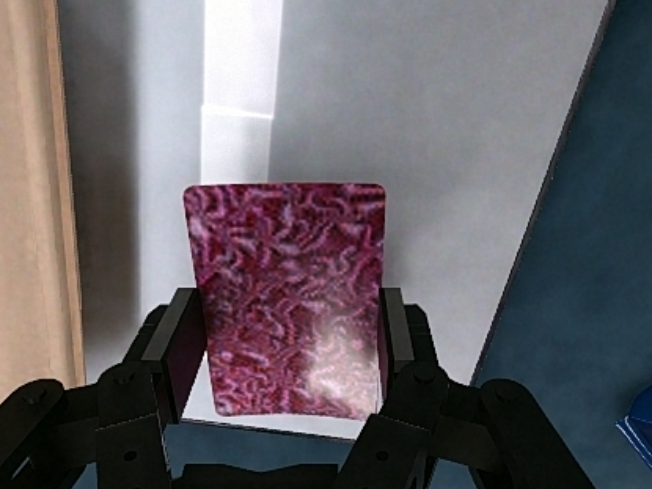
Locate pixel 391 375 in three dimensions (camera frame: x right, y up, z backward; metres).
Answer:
(0.017, -0.033, -0.139)

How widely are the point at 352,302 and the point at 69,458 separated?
86mm

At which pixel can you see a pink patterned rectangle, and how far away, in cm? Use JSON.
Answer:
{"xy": [264, 290], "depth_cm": 17.1}

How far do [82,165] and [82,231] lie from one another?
2.8 centimetres

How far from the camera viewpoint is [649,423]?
23.1 centimetres

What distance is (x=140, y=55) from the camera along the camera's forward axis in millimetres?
184

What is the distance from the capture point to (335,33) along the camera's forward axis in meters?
0.179

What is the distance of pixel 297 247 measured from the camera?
0.164 meters

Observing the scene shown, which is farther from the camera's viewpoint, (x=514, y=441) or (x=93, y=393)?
(x=93, y=393)

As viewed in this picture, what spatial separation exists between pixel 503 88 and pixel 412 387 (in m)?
0.112

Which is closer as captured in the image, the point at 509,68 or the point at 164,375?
the point at 164,375

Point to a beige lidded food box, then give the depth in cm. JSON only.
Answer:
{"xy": [47, 0], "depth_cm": 13.8}

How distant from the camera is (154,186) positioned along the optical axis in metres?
0.206

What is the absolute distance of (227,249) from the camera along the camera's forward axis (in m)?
0.163

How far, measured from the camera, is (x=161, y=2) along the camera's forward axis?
6.95 inches

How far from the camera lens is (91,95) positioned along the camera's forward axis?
0.191 metres

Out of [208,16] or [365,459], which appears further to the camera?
[208,16]

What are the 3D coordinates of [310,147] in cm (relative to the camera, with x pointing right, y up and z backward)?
(-0.5, 3.5, -19.7)

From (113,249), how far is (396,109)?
4.81 inches
